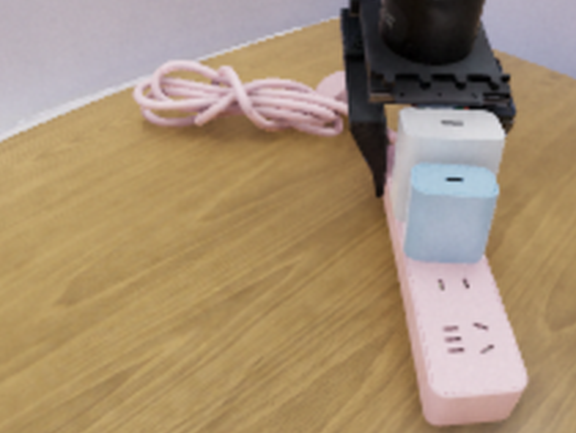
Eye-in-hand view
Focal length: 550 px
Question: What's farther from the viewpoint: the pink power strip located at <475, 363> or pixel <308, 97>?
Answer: pixel <308, 97>

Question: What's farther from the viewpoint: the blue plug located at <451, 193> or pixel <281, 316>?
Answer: pixel <281, 316>

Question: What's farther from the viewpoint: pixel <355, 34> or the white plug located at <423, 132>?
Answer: pixel <355, 34>

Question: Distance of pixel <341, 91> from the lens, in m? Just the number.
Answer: 0.426

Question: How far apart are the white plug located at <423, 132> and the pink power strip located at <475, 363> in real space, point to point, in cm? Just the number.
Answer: 11.6

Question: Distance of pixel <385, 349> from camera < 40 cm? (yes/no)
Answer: yes

